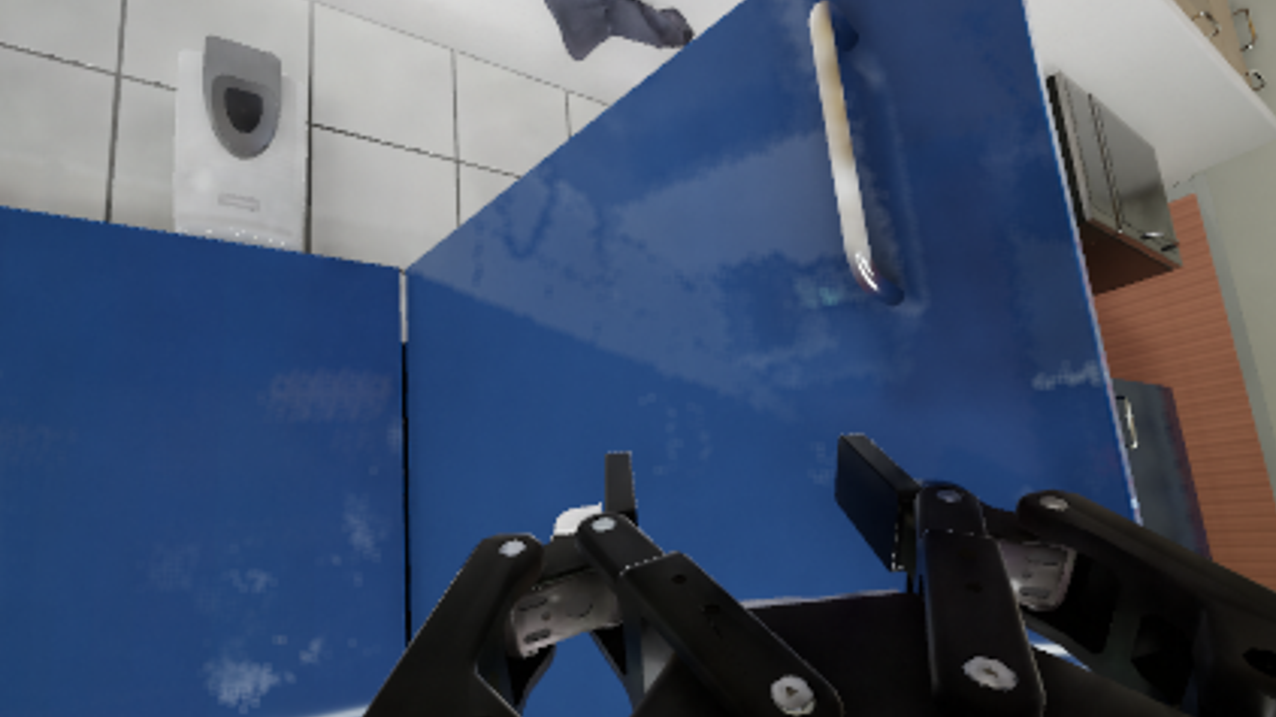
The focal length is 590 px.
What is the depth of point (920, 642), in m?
0.088
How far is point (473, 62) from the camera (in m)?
0.979
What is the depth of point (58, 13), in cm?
69.5
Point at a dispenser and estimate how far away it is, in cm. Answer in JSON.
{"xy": [234, 89], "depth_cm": 67.7}
